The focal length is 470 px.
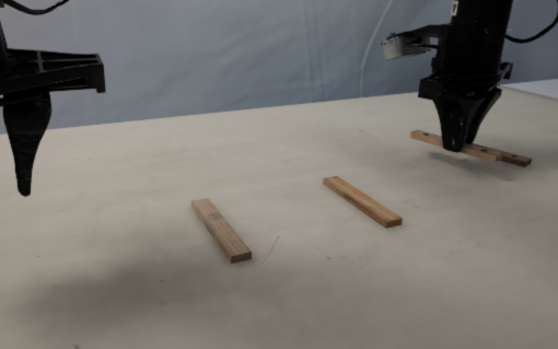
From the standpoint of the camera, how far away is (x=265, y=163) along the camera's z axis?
0.578 meters

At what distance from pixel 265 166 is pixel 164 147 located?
0.150 meters

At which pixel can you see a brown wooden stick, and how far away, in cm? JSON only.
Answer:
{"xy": [363, 202], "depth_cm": 46.6}

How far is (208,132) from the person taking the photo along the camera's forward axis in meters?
0.687

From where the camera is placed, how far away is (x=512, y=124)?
765 millimetres

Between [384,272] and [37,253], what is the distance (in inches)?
10.99

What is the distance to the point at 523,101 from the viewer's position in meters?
0.912

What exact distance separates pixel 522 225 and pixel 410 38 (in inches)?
9.56

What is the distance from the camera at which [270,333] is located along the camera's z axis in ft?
0.986

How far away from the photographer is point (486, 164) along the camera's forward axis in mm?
594

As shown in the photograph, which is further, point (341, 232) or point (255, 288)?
point (341, 232)

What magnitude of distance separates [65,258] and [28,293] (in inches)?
1.84

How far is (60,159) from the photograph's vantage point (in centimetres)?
57.3

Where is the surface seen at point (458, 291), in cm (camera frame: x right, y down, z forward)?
(13.0, 8.5, 35.0)

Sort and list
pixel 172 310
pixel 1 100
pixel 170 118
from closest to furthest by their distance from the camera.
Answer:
pixel 1 100 < pixel 172 310 < pixel 170 118

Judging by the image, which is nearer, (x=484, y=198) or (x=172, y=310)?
(x=172, y=310)

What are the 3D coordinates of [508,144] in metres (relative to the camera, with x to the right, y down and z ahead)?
(0.314, -0.040, 0.668)

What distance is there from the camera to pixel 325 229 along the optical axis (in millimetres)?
430
